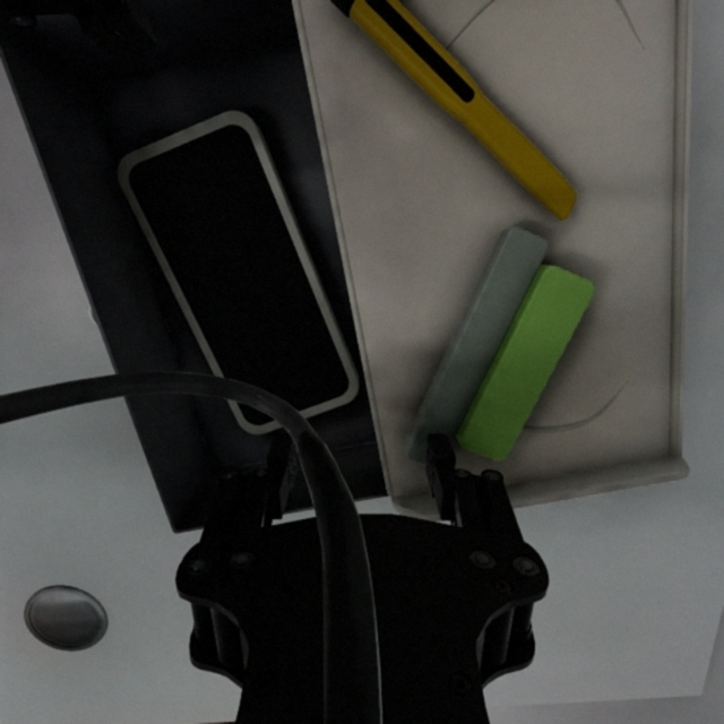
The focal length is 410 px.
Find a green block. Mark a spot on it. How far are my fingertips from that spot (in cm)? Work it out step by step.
Where the fingertips would meet: pixel (361, 458), depth ≈ 16.6 cm
Green block: pixel (500, 375), depth ≈ 16.1 cm
Forward = object depth - fingertip depth = 16.1 - 16.6 = -0.5 cm
Right of the fingertips ≈ 5.5 cm
Down from the fingertips ≈ -3.4 cm
Straight-line distance = √(forward² + right² + down²) = √((-0.5)² + 5.5² + (-3.4)²) = 6.5 cm
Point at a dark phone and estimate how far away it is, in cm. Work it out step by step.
Position in the image: (229, 177)
Edge pixels: (178, 303), (307, 248)
Apparent span = √((307 - 178)² + (303 - 248)²) = 140 px
Actual span ≈ 7.6 cm
Distance from the camera = focal length × actual span / apparent span = 410 × 7.6 / 140 = 22.3 cm
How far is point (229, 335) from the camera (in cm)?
22.6
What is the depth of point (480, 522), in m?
0.119
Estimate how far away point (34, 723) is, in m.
0.323
